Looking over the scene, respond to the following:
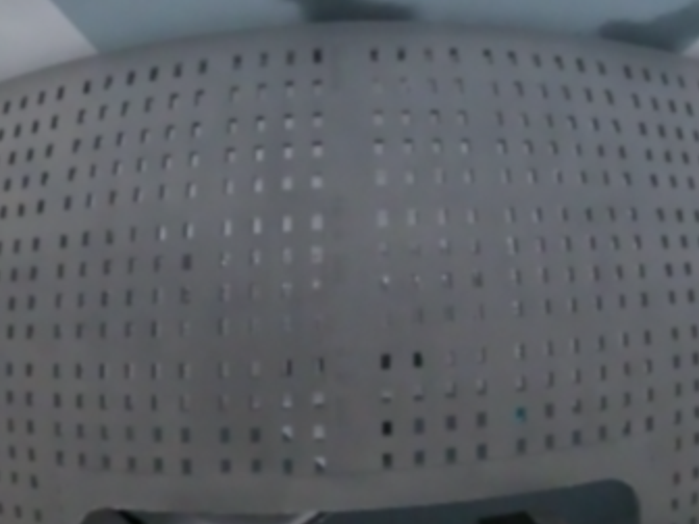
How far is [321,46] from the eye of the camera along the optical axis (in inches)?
3.42

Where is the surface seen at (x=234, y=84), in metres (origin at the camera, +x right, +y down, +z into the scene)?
(-0.021, -0.033, 0.086)

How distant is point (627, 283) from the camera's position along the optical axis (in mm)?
80

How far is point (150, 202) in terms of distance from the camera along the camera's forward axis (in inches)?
3.22

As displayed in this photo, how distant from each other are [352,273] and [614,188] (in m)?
0.05

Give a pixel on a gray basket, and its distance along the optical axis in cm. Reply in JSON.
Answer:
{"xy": [564, 190], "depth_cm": 8.3}

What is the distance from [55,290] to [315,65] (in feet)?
0.20

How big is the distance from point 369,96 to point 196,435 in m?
0.07

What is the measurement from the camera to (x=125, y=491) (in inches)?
2.89

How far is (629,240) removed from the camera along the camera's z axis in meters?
0.08

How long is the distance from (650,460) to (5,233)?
0.424 ft

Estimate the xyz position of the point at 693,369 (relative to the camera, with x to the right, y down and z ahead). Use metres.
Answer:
(0.065, 0.019, 0.077)

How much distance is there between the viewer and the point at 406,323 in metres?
0.08

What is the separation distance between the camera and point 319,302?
0.08 m

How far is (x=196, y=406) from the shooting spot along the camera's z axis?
0.08 meters
